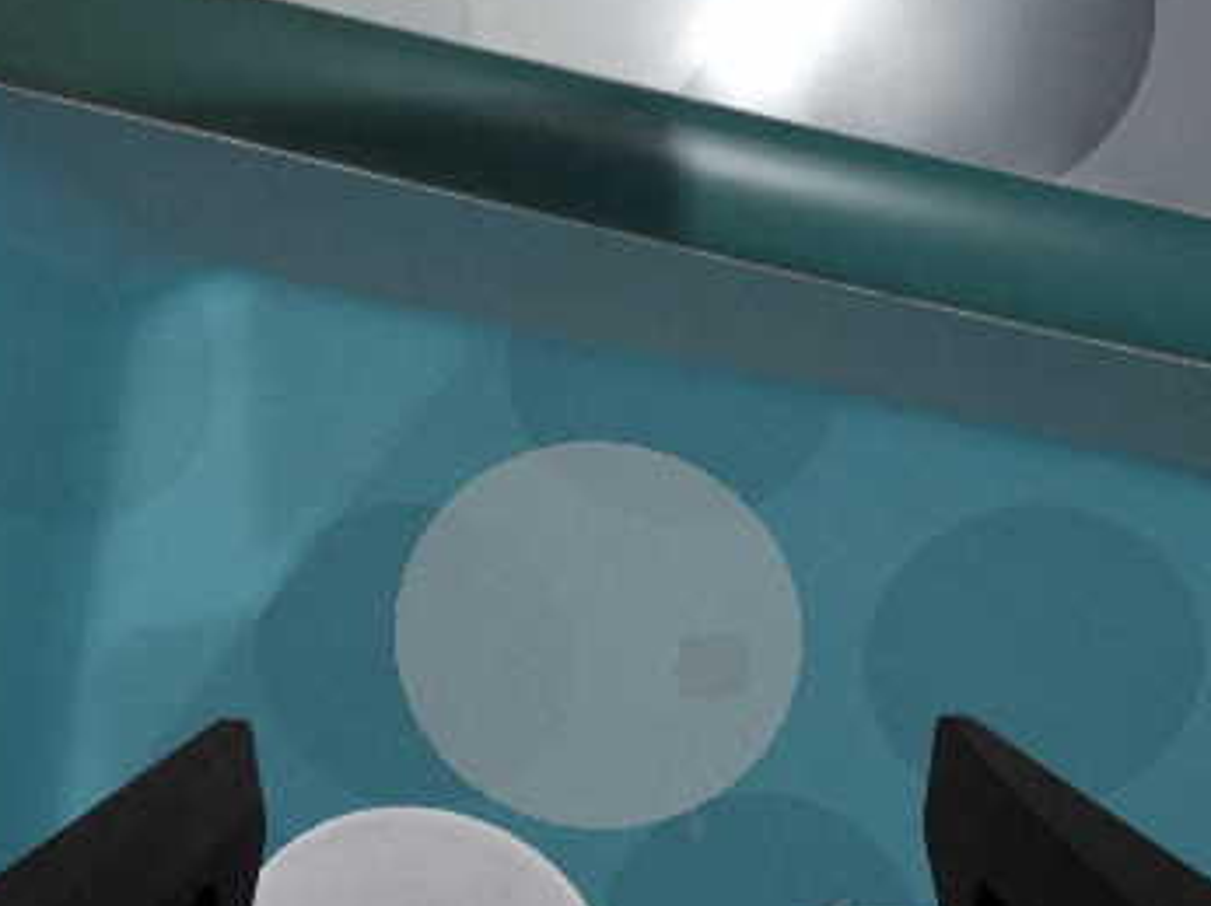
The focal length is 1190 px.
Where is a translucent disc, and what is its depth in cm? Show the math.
Location: (523, 666)
Edge pixels: (396, 634), (801, 634)
Span in pixels = 801 - 396 = 405 px
Real span ≈ 6.2 cm
Depth = focal length · real span / span in pixels = 1190 · 6.2 / 405 = 18.2 cm
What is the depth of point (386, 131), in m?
0.09
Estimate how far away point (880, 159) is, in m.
0.09
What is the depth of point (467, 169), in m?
0.09
